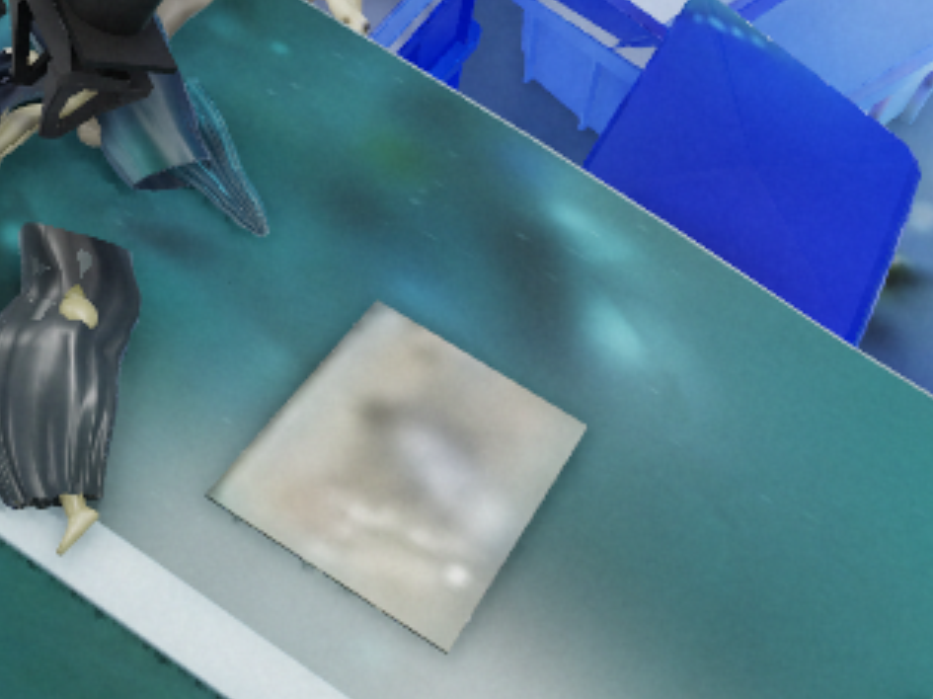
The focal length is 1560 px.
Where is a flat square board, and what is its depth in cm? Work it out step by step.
Location: (451, 448)
Edges: (293, 394), (517, 541)
Size in pixels = √((517 − 293)² + (541 − 394)²) = 268 px
True size ≈ 16.7 cm
Depth = focal length × true size ÷ size in pixels = 1560 × 16.7 ÷ 268 = 97.2 cm
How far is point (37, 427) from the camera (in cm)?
91.0
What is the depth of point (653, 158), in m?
1.47
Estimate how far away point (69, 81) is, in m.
0.93
